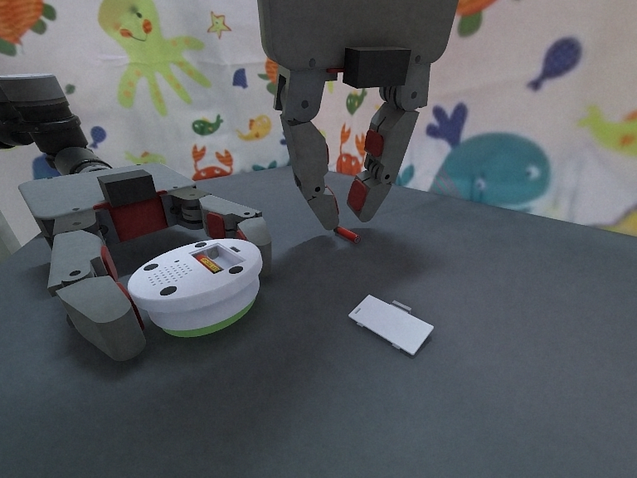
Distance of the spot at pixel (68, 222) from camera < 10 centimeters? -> no
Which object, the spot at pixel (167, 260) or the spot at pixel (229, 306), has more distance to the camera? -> the spot at pixel (167, 260)
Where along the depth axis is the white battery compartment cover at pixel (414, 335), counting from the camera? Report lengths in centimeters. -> approximately 16.3 centimeters
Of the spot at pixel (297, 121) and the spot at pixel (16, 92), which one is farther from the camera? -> the spot at pixel (16, 92)
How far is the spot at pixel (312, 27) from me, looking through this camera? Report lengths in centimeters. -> approximately 17.7 centimeters
